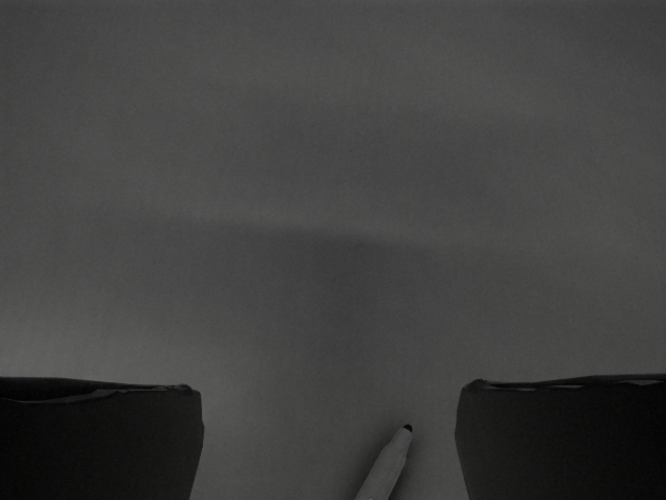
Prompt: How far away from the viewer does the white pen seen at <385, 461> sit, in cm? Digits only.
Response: 17.7

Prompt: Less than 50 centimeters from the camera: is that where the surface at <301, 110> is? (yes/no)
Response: yes

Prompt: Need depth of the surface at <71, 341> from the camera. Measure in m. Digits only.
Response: 0.182

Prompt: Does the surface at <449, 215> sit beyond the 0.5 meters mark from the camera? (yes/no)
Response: no

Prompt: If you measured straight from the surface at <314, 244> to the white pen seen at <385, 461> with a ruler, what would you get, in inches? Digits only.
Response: 3.3

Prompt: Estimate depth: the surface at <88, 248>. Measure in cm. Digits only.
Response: 19.9

